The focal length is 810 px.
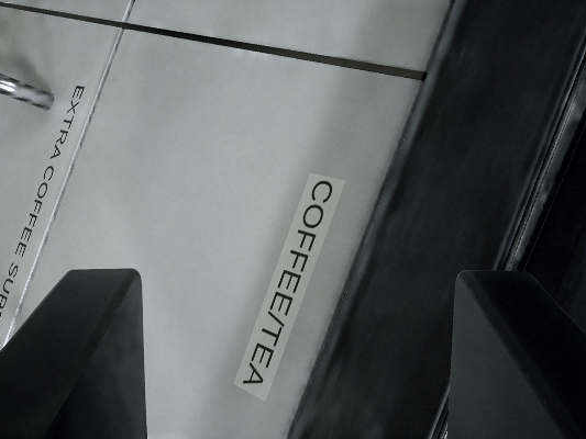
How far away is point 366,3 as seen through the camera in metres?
0.227

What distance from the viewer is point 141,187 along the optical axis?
0.286 m

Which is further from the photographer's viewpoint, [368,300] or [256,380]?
[256,380]

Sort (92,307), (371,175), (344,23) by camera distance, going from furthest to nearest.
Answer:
(344,23)
(371,175)
(92,307)

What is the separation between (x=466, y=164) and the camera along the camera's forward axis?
0.179 m

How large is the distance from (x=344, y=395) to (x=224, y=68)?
0.126 m

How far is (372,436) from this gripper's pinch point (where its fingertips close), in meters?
0.100

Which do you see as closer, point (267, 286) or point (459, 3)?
point (459, 3)

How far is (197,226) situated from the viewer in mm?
257

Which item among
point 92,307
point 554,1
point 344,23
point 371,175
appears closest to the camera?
point 92,307

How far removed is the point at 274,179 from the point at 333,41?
0.143 feet

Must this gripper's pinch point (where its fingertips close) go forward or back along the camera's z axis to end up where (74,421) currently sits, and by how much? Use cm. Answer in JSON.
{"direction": "back", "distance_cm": 3.0}

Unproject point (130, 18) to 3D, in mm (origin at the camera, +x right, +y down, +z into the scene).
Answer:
(-65, -80, 320)

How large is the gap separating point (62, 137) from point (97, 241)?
0.062 meters

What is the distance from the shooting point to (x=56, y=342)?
0.062 meters

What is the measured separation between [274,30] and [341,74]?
0.122 ft

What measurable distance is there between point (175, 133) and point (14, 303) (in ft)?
0.362

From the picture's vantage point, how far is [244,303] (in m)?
0.233

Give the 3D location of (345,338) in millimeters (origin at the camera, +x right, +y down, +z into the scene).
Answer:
(12, 28, 191)

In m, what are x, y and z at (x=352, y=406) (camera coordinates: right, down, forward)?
(0.014, 0.043, 0.185)

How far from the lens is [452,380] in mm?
84

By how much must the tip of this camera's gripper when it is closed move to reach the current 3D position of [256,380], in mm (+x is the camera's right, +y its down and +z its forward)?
(-10, 29, 135)

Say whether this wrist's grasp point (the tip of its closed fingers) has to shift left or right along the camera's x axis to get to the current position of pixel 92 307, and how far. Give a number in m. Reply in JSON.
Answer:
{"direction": "left", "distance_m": 0.018}

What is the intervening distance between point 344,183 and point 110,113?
0.133 metres

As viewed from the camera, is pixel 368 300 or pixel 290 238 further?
pixel 290 238

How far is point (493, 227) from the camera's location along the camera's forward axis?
0.170m

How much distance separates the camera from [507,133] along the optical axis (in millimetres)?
173
